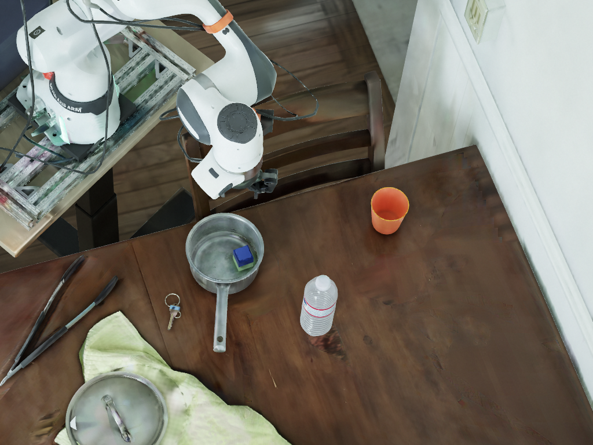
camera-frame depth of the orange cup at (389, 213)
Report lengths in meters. 3.36
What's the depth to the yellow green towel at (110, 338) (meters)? 3.19
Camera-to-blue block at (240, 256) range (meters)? 3.25
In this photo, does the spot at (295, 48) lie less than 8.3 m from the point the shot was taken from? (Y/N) Y
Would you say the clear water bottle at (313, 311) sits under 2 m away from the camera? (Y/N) N
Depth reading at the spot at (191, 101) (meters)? 2.80
